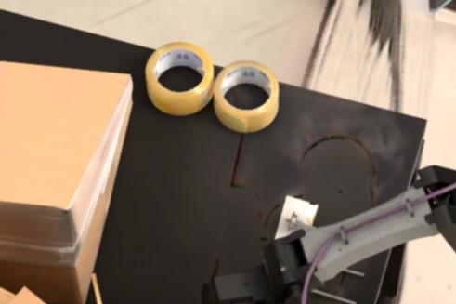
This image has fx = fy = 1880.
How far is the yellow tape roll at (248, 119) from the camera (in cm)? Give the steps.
Real span ≈ 11.4 cm
Edge pixels: (246, 60), (246, 132)
Apparent span = 132 - 60 = 72 px
Depth = focal length × real span / apparent span = 1880 × 11.4 / 72 = 297.7 cm
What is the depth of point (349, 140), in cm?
297.8
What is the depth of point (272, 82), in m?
2.961
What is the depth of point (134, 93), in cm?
300.5
